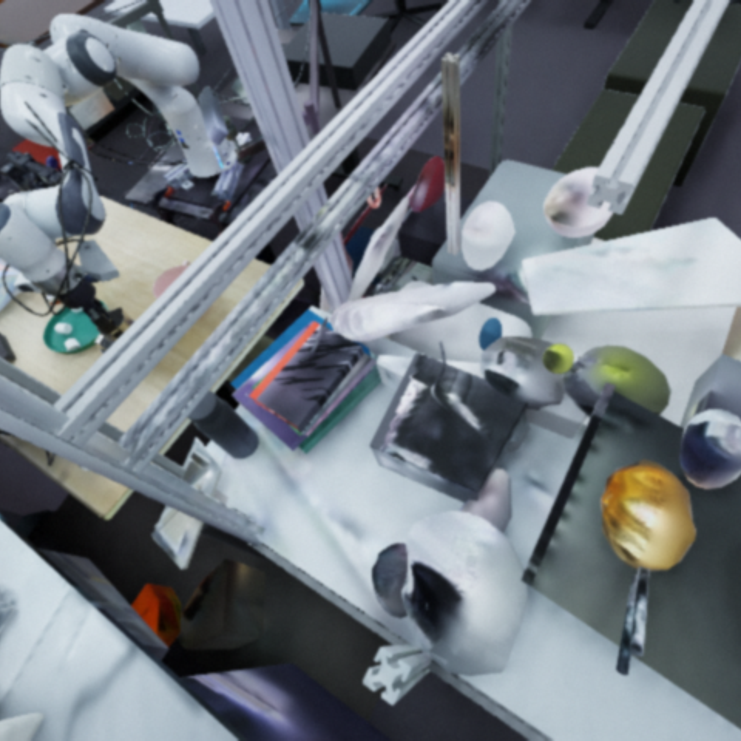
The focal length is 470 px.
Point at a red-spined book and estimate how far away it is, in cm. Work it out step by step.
Location: (315, 377)
Endpoints: (274, 414), (339, 334)
Size in pixels = sqrt((339 - 274)^2 + (414 - 334)^2) = 103 px
Physical size: about 22.9 cm
Distance = focal length * physical size / size in pixels = 470 * 22.9 / 103 = 104.5 cm
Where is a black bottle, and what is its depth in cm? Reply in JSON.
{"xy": [240, 440], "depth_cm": 104.3}
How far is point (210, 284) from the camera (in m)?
0.608
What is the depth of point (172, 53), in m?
1.262
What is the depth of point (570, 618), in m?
0.875
